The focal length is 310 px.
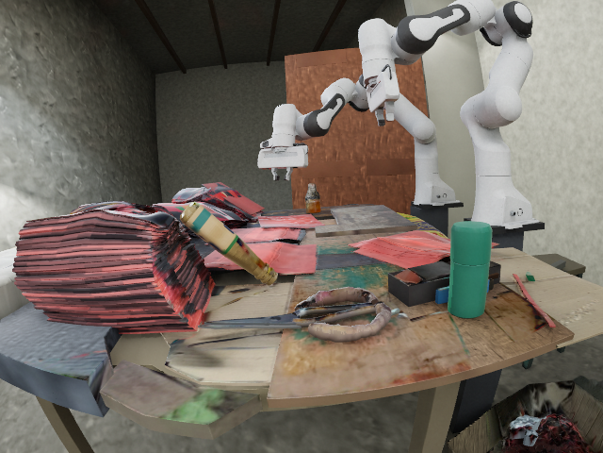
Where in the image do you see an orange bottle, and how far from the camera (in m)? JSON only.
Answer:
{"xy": [310, 196], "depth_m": 1.253}

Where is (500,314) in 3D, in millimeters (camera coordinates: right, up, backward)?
(244, -108, -312)

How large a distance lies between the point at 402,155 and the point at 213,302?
6.705 ft

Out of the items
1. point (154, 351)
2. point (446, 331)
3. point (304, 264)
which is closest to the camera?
point (446, 331)

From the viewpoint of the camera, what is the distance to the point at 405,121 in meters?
1.260

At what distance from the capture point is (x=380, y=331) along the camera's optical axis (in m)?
0.324

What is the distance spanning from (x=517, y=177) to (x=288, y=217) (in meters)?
1.966

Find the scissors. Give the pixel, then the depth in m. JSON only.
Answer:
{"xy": [320, 325], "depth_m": 0.321}

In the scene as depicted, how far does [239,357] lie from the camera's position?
0.307m

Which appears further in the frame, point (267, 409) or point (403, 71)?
point (403, 71)

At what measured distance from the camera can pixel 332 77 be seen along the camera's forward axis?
86.56 inches

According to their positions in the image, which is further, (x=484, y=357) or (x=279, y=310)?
(x=279, y=310)

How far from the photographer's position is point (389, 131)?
2.173m

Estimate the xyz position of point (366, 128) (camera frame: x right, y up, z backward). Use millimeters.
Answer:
(487, 735, -2208)

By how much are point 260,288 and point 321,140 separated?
1.951 m

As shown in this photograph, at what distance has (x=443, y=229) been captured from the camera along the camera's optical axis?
1.290 meters

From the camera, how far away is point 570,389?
0.737m

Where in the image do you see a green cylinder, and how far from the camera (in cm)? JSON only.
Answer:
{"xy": [465, 303], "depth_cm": 31.6}

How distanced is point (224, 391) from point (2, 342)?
0.333 m

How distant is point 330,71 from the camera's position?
2.193m
